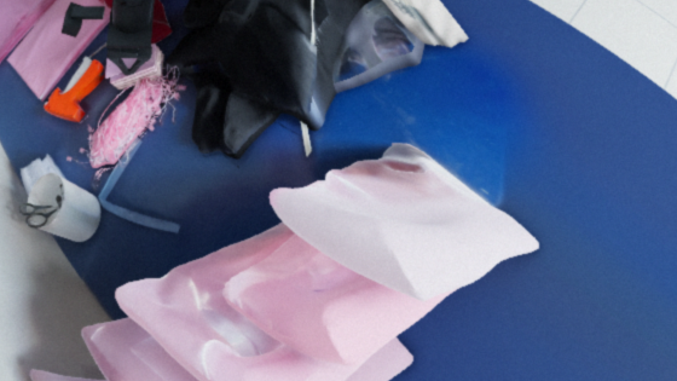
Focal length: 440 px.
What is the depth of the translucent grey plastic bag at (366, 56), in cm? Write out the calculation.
True size ≈ 13.0 cm
Edge pixels: (334, 87), (402, 24)
Size in the image = √((402 - 334)² + (87 - 24)²) = 93 px
Distance from the camera = focal length · true size / size in the image = 440 · 13.0 / 93 = 61.5 cm
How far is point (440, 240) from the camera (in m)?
0.327
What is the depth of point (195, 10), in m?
0.637
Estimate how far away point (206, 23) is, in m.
0.631
